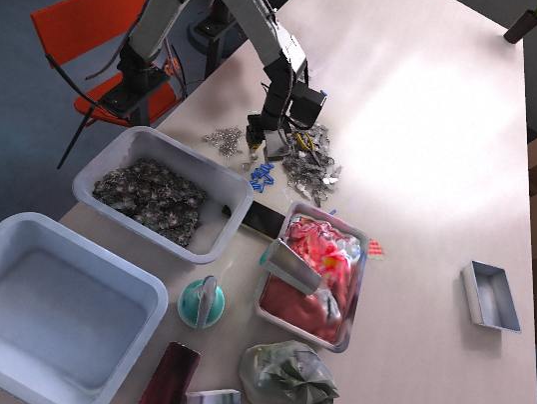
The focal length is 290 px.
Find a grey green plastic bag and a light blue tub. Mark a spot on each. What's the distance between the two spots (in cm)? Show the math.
Grey green plastic bag: pixel (265, 370), depth ≈ 50.5 cm
Light blue tub: pixel (74, 359), depth ≈ 53.2 cm
Offset in the image plane ≈ 34.4 cm
Depth offset = 53.2 − 50.5 = 2.7 cm
Distance = √(offset in the image plane² + depth offset²) = √(34.4² + 2.7²) = 34.5 cm
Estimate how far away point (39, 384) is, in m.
0.448
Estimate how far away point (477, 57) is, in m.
1.493
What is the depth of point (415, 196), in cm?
93.7
